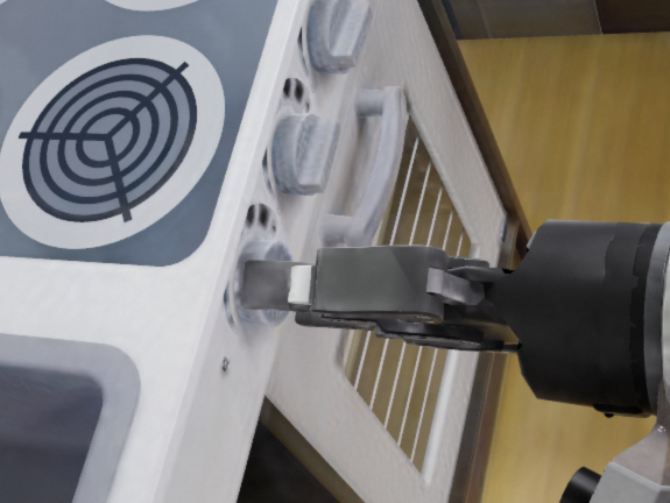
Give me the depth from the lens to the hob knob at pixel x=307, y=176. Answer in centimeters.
59.5
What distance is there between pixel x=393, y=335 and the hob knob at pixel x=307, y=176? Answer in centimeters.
10.3
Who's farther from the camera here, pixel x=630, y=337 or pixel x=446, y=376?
pixel x=446, y=376
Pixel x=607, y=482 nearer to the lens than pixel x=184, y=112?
Yep
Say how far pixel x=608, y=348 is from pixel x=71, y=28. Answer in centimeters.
30.8
